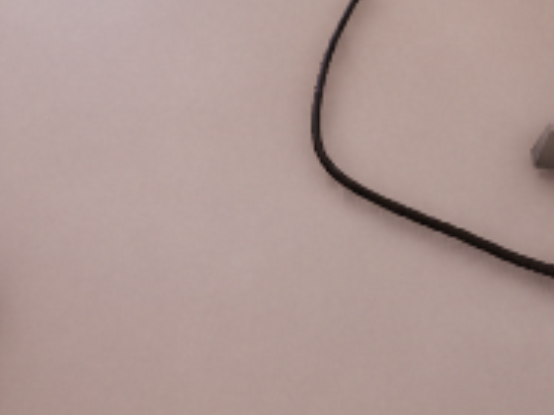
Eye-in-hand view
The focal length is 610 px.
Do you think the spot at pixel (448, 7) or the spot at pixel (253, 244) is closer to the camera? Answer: the spot at pixel (253, 244)
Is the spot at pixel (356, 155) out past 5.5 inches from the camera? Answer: yep
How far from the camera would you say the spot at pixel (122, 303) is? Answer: 7.5 inches
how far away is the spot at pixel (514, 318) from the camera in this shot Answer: 7.6 inches
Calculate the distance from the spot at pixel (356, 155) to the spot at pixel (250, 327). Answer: 3.2 inches
